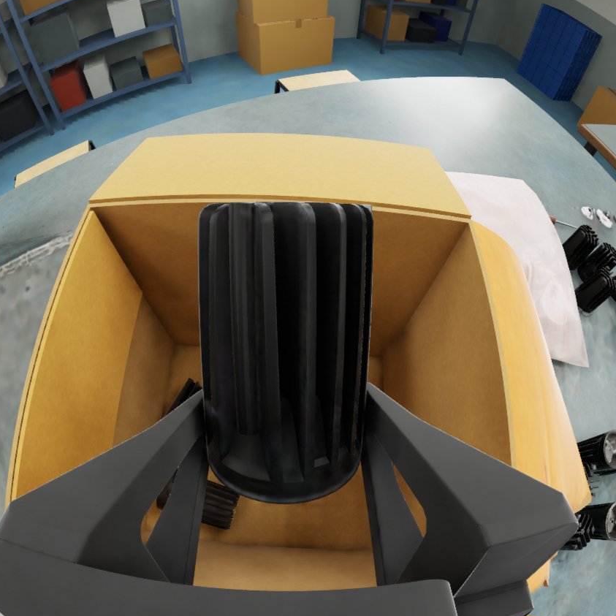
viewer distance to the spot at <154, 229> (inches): 9
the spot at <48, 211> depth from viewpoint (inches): 21
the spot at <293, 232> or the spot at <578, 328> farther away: spot at <578, 328>
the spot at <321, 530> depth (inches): 13
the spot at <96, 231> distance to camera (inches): 8
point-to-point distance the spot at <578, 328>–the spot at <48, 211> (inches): 35
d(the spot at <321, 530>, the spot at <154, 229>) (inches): 13
